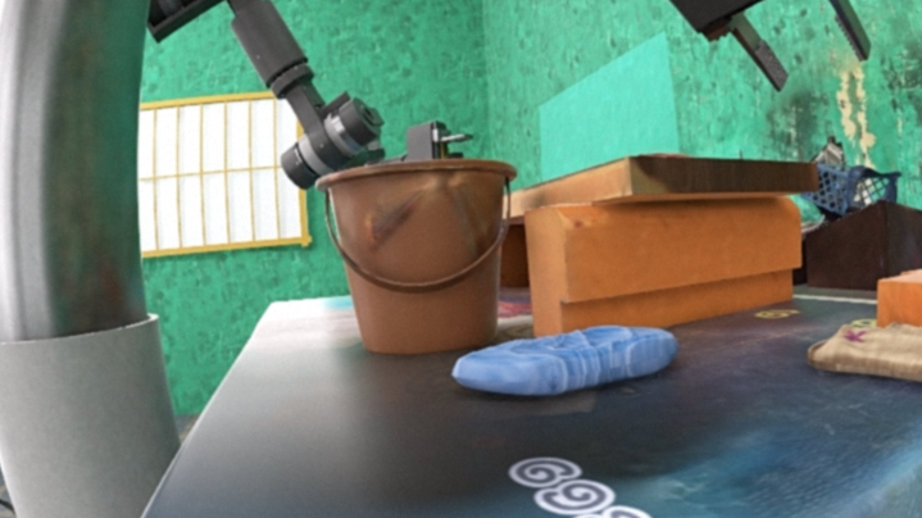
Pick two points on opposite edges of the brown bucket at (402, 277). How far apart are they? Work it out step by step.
Real size ~ 14.6 cm
Edges: (414, 160), (432, 353)
Apparent size = sqrt((432 - 414)**2 + (353 - 160)**2) = 194 px
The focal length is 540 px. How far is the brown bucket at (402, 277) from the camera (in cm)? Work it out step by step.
Distance from the camera = focal length * real size / apparent size = 540 * 14.6 / 194 = 40.6 cm
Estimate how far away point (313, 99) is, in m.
0.758
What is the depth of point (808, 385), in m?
0.241
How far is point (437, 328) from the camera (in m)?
0.400
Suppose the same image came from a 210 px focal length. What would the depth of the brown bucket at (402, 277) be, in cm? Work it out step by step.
Distance from the camera = focal length * real size / apparent size = 210 * 14.6 / 194 = 15.8 cm
